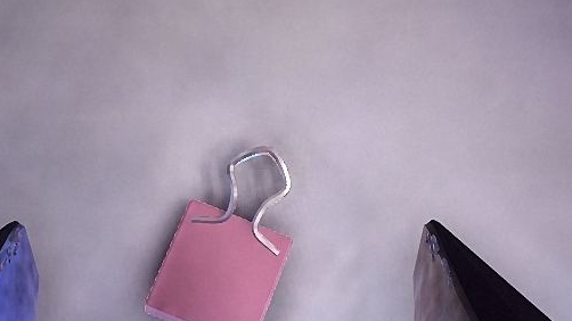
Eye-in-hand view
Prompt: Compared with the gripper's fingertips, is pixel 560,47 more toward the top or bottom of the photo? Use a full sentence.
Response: Pixel 560,47 is closer to the top edge than the gripper's fingertips.

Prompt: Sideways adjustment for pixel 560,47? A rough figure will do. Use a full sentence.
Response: The lateral move that lines the hand up with pixel 560,47 is 5 centimeters right.

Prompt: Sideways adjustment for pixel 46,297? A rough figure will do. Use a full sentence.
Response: The lateral move that lines the hand up with pixel 46,297 is 3 centimeters left.

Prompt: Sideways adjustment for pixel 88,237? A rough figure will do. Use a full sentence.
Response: The lateral move that lines the hand up with pixel 88,237 is 2 centimeters left.

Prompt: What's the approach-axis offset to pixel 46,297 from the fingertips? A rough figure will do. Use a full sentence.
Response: The fingertips would draw even with pixel 46,297 after a forward move of 2 centimeters.

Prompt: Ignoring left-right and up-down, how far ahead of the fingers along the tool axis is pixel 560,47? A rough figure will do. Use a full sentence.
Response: The remaining forward travel before the fingers are even with pixel 560,47 is 5 centimeters.

